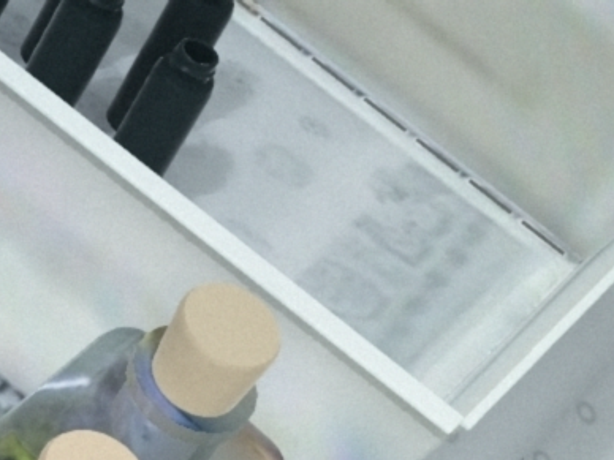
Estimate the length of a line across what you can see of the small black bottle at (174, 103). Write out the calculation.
Real size: about 1.9 cm
Opposite edges: (142, 85), (198, 118)
Size in the image = sqrt((198 - 142)^2 + (118 - 85)^2) = 65 px
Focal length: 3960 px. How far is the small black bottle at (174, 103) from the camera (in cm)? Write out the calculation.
Depth = focal length * real size / size in the image = 3960 * 1.9 / 65 = 115.8 cm
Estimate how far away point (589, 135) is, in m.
1.243
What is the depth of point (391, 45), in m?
1.264
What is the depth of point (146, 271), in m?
1.072
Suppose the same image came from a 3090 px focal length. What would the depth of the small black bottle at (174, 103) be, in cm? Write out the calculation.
Depth = focal length * real size / size in the image = 3090 * 1.9 / 65 = 90.3 cm
